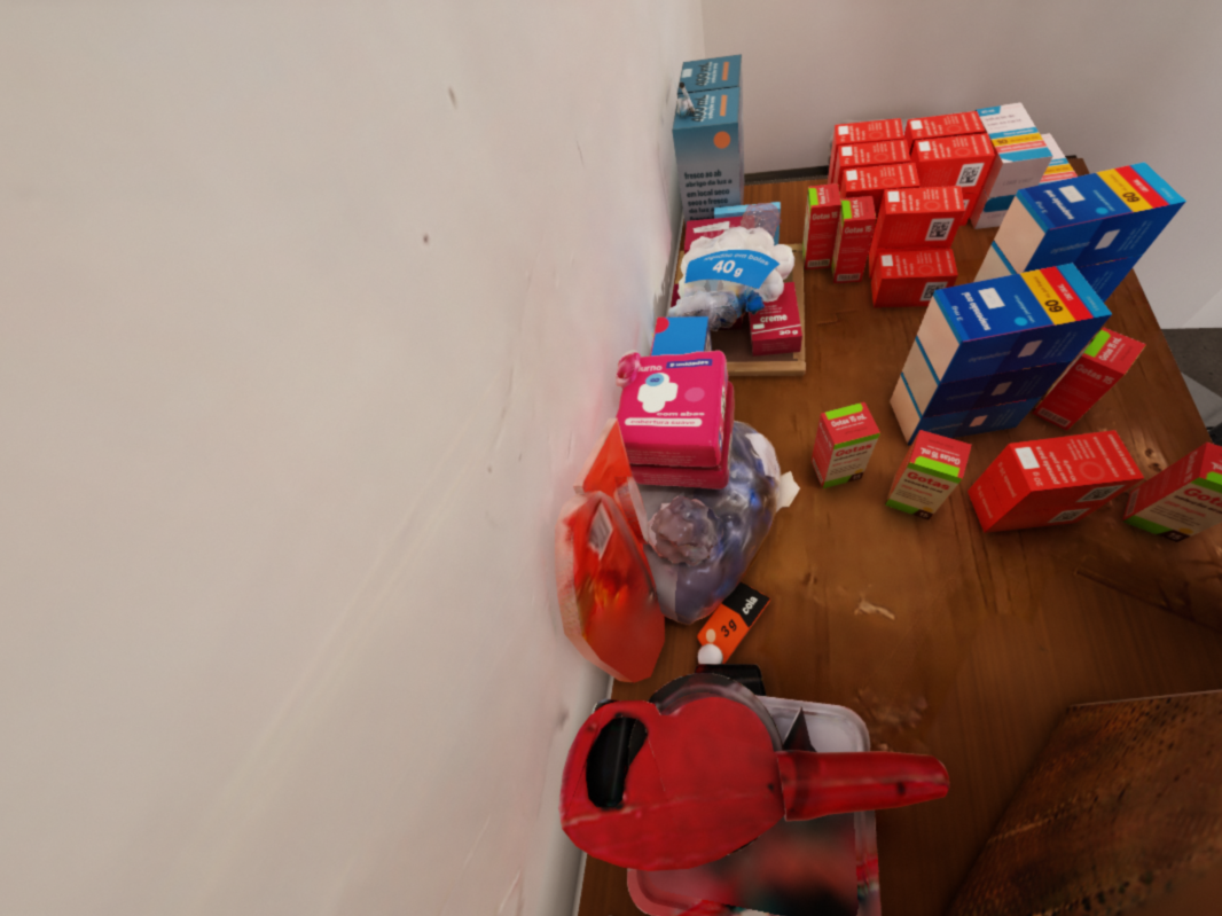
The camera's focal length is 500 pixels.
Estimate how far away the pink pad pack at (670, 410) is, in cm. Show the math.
Physical size: about 9.2 cm
Edges: (670, 465), (672, 354)
Apparent size = sqrt((672 - 670)^2 + (465 - 354)^2) = 111 px
Distance = focal length * physical size / apparent size = 500 * 9.2 / 111 = 41.4 cm
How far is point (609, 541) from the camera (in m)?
0.333
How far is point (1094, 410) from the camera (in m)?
0.485
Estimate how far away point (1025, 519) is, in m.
0.423
